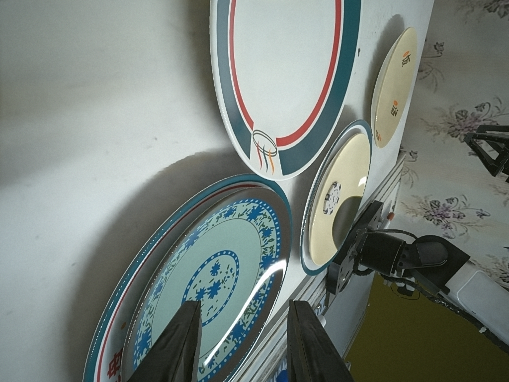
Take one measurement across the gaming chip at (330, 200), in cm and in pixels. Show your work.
Physical size ≈ 3.8 cm
Edge pixels: (326, 214), (337, 182)
Size in the image = √((337 − 326)² + (214 − 182)²) = 34 px
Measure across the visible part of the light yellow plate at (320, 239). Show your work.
Physical size ≈ 14.9 cm
Edge pixels: (315, 264), (359, 132)
Size in the image = √((359 − 315)² + (264 − 132)²) = 139 px
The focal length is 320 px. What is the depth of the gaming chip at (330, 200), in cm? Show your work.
Distance from the camera = focal length × physical size / size in the image = 320 × 3.8 / 34 = 35.8 cm
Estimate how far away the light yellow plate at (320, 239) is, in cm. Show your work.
Distance from the camera = focal length × physical size / size in the image = 320 × 14.9 / 139 = 34.3 cm
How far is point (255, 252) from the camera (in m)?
0.25
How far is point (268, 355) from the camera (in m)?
0.39
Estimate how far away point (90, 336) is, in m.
0.15
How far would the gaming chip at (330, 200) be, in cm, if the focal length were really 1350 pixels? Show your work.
Distance from the camera = focal length × physical size / size in the image = 1350 × 3.8 / 34 = 150.9 cm
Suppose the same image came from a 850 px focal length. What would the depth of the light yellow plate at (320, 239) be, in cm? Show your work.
Distance from the camera = focal length × physical size / size in the image = 850 × 14.9 / 139 = 91.1 cm
